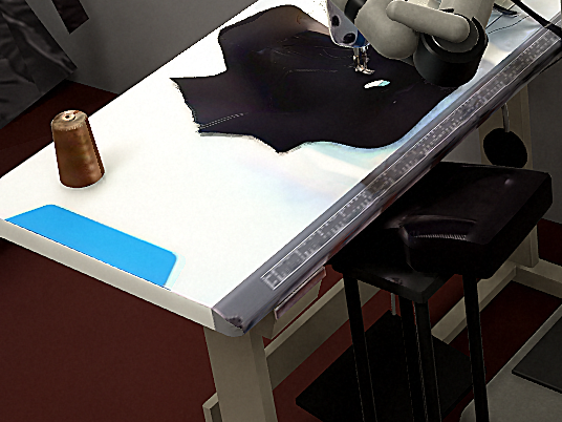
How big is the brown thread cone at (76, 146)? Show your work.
True span ≈ 11.7 cm
Edges: (69, 110), (84, 186)
Span in the image = √((84 - 69)² + (186 - 110)²) = 77 px
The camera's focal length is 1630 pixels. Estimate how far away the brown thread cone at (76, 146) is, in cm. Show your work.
Distance = focal length · true span / span in the image = 1630 · 11.7 / 77 = 247.7 cm
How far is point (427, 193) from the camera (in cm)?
249.1
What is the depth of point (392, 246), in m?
2.434
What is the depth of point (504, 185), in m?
2.490
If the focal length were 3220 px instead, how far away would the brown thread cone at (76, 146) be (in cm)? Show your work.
Distance = focal length · true span / span in the image = 3220 · 11.7 / 77 = 489.3 cm
